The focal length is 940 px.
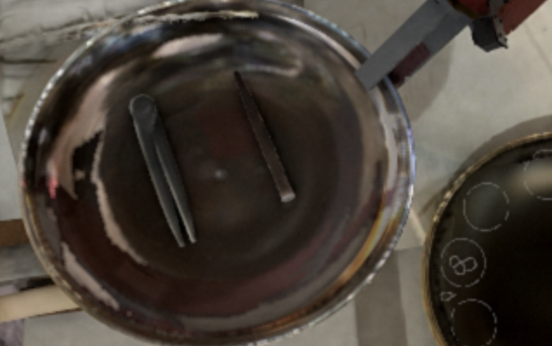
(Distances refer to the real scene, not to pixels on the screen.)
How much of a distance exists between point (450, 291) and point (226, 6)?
0.425 m

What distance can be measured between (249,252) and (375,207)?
11.1 cm

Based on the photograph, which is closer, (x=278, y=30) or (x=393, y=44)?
(x=393, y=44)

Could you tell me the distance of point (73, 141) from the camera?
0.815m

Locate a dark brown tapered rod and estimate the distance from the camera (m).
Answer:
[276,171], 0.798 m

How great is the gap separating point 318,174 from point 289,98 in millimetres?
78

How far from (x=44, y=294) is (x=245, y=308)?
0.575ft

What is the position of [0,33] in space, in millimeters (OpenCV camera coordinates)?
(-242, -122, 856)

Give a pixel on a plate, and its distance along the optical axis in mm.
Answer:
[308,254], 770 mm

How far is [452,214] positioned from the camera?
1.064 metres

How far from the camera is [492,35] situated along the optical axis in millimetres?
759

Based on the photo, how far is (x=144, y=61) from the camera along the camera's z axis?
847mm

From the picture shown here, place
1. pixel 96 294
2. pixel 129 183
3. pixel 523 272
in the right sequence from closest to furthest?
1. pixel 96 294
2. pixel 129 183
3. pixel 523 272

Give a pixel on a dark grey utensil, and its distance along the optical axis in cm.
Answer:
(157, 148), 81.3 cm

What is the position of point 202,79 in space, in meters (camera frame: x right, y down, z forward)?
(-0.065, -0.083, 0.846)

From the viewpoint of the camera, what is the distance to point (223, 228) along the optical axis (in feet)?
2.584

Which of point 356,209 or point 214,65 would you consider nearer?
point 356,209

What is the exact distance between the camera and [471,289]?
1063 millimetres

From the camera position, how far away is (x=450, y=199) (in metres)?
1.056

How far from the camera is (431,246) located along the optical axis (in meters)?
1.050
